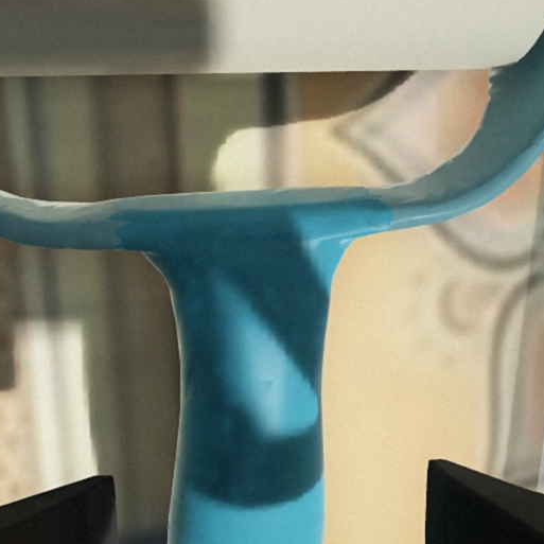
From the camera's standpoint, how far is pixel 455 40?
0.14 m

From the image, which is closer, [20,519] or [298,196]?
[20,519]

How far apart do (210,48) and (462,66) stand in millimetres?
43

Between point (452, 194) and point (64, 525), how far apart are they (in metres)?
0.07

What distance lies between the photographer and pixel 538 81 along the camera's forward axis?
14.6cm

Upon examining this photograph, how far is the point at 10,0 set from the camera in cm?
11.6

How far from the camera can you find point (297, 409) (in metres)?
0.14

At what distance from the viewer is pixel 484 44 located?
5.47 inches

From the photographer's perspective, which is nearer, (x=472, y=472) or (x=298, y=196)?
(x=472, y=472)

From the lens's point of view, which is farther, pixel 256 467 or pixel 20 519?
pixel 256 467

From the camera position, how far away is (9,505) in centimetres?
11.0

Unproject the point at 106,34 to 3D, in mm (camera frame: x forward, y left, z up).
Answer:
(123, 22, 31)

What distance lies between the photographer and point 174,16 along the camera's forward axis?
12.2 cm

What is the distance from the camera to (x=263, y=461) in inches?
5.42

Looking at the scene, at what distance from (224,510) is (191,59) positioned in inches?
2.63

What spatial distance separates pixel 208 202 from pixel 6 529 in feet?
0.19

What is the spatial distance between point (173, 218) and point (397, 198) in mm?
35

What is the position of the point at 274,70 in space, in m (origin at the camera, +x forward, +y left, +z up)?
(0.140, 0.000, 0.030)

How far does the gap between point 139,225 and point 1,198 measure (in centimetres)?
2.0

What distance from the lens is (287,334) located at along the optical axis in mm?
133

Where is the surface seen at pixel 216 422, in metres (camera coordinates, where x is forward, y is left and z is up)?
(0.136, 0.008, -0.022)
